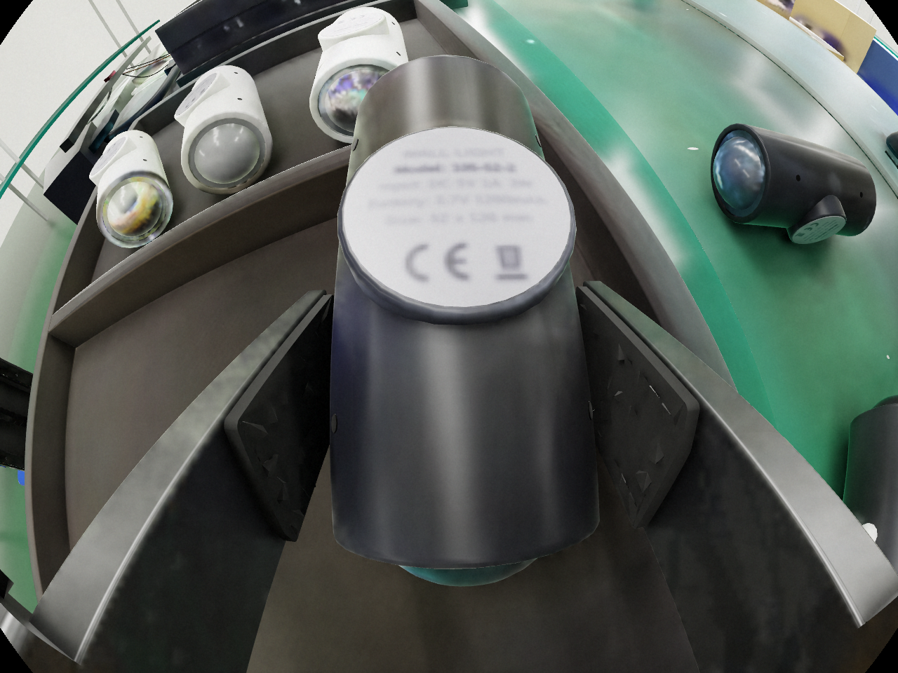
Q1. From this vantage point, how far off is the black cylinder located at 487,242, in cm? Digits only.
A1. 4.9

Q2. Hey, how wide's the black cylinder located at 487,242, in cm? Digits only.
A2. 4.1

